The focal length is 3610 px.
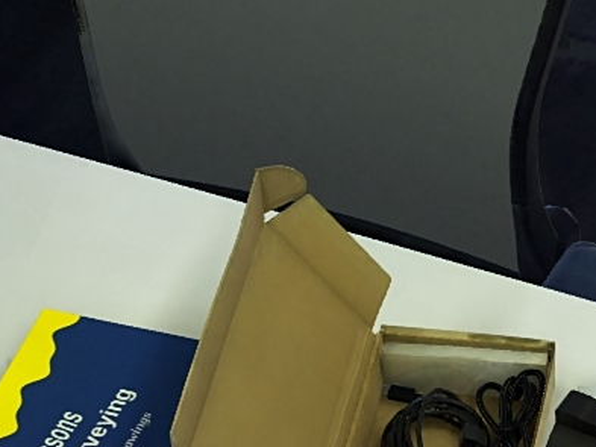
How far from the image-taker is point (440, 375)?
2474mm

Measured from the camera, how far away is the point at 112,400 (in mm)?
2441

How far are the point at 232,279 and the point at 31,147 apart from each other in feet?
1.354

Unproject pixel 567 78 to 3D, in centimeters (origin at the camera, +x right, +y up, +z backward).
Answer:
(29.3, 15.8, -391.5)

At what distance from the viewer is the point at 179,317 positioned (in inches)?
101.06

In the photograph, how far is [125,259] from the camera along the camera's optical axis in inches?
103.02

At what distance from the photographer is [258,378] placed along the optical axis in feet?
7.728

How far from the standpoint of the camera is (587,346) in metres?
2.516

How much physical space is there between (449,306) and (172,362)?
0.712ft

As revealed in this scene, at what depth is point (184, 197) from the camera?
266.4cm

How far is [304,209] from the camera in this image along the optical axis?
244.4 cm

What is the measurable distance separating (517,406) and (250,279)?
218mm

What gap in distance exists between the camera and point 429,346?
2471 mm

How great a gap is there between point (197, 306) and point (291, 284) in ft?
0.541

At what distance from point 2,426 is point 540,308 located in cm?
39.5

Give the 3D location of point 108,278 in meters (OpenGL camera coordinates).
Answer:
(-0.136, -0.039, -2.603)

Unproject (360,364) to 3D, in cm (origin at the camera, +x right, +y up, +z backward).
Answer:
(4.2, -9.5, -244.9)
